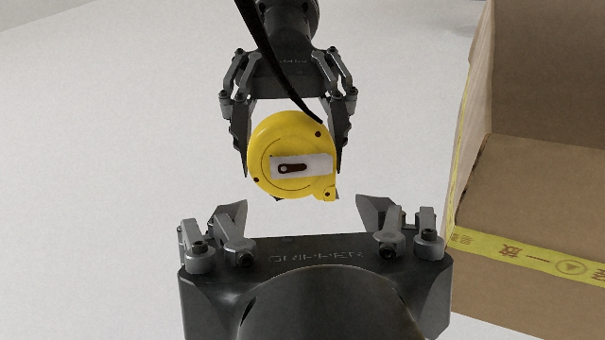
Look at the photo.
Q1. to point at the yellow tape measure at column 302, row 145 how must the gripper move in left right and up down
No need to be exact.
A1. You'd go 0 cm to the right and 3 cm up.

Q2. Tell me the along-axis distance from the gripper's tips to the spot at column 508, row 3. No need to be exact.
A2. The spot at column 508, row 3: 8 cm.

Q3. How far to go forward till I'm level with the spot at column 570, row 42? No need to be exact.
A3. Looks like 1 cm.

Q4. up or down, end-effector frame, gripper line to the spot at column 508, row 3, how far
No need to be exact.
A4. Nudge it 14 cm up.

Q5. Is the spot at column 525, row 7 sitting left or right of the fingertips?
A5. Right.

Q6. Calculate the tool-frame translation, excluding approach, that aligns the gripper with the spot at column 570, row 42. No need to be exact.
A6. Move 17 cm to the right and 10 cm up to align with the spot at column 570, row 42.

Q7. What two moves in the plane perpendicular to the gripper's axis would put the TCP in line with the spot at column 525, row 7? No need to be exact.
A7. In the gripper's frame, pointing the fingers straight at the spot at column 525, row 7 calls for a shift of 18 cm to the right and 13 cm up.

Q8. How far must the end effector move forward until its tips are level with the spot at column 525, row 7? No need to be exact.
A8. Approximately 7 cm.

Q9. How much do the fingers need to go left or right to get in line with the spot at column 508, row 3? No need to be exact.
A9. 18 cm to the right, roughly.

